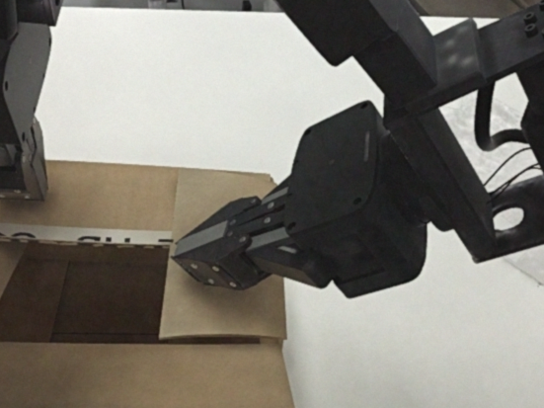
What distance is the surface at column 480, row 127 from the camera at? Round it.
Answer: 26 cm.
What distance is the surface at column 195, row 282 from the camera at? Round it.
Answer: 37 cm.
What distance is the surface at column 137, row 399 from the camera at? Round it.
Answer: 28 cm.
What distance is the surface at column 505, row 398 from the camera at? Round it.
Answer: 45 cm.
